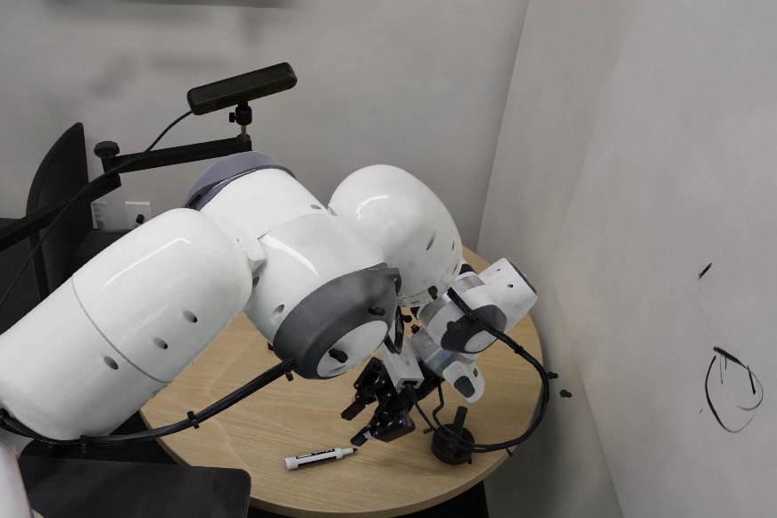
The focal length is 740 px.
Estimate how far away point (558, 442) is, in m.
1.343
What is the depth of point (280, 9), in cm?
163.0
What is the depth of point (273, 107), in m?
1.798
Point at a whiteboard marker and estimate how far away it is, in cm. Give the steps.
Location: (316, 459)
Endpoints: (284, 464), (357, 448)
Size in pixels = √((357 - 284)² + (464 - 448)²) = 75 px
Actual size ≈ 12.2 cm
Depth = focal length · actual size / size in pixels = 740 · 12.2 / 75 = 120.4 cm
